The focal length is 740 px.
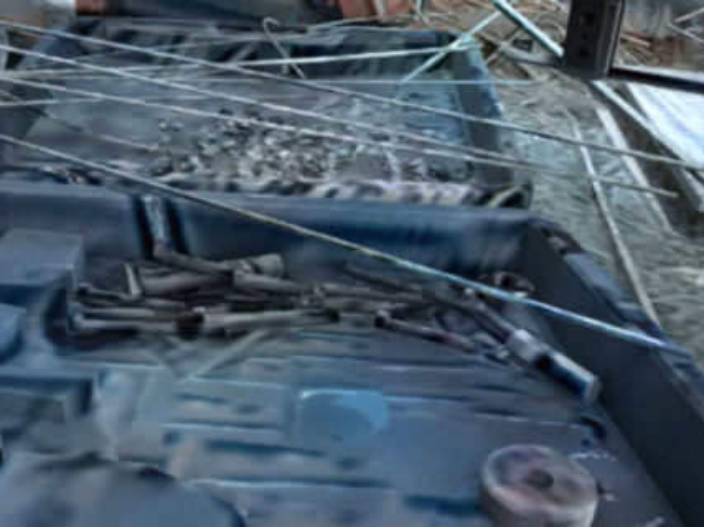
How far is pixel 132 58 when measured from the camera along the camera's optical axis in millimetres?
563

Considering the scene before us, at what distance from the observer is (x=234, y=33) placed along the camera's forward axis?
1.815ft

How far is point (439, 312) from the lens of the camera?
1.037ft

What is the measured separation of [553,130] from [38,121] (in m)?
0.38

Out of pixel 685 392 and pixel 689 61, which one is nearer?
pixel 685 392

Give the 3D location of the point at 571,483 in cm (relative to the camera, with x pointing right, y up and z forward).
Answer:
(6.1, -6.1, 20.5)

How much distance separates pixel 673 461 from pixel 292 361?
0.13m

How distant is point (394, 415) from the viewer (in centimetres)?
24.4

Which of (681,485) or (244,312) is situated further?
(244,312)

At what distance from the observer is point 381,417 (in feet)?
0.80

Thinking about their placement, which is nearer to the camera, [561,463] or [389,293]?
[561,463]

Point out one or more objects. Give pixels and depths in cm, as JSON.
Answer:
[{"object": "short shiny cylinder", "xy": [516, 346], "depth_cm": 27.9}, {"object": "long pale strip", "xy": [597, 86], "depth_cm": 47.0}]

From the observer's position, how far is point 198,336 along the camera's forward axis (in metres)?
0.28

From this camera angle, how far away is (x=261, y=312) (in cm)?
29.7

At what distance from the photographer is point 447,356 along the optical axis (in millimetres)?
282

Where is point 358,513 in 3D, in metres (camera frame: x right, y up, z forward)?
(0.002, -0.068, 0.202)

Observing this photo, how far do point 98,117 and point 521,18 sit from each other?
0.30 m

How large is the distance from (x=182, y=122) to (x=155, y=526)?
344mm
